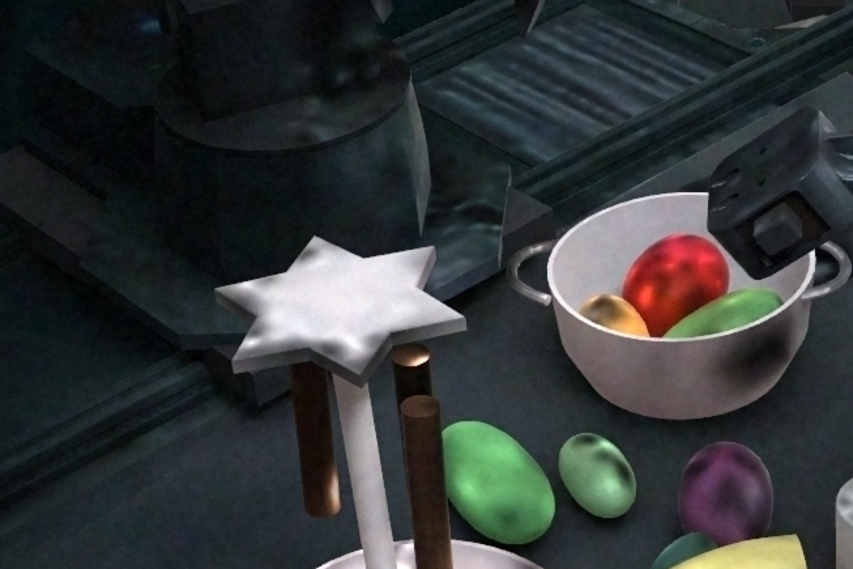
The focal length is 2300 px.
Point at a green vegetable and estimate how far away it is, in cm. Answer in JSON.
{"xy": [527, 506], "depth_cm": 96.7}
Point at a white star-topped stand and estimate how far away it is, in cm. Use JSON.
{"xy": [342, 294], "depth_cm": 81.0}
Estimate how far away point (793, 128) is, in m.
0.78
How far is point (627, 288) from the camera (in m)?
1.07
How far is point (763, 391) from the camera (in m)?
1.05
